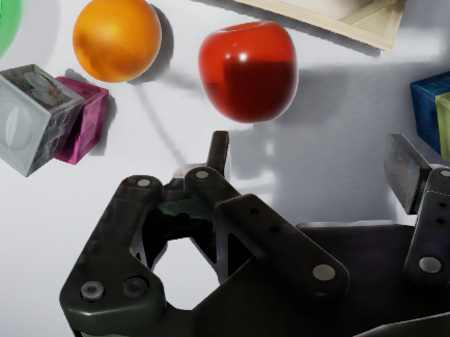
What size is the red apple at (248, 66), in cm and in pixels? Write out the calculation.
Real size: about 7.8 cm
Edges: (242, 23), (256, 123)
Size in the image = sqrt((256 - 242)^2 + (123 - 23)^2) = 101 px
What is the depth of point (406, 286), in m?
0.071
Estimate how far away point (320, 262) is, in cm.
7.4
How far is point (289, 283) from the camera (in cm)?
7.2
